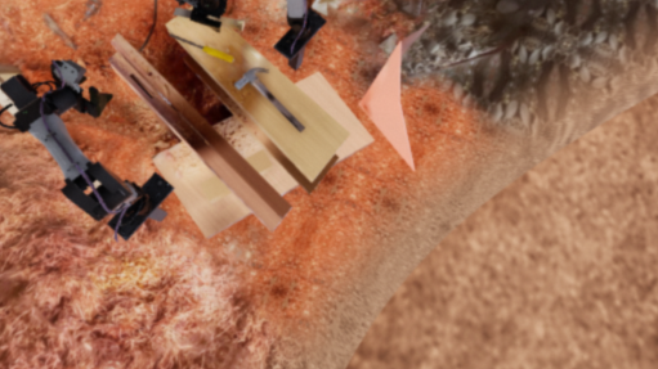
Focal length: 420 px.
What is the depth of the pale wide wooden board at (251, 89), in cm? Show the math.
Actual size ≈ 19.0 cm
Edge pixels: (238, 103), (275, 66)
Size in the image = √((275 − 238)² + (103 − 66)²) = 52 px
Depth = focal length × actual size ÷ size in the image = 420 × 19.0 ÷ 52 = 153.5 cm
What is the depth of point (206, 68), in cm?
146.7
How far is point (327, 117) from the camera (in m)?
1.453
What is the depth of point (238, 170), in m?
1.399
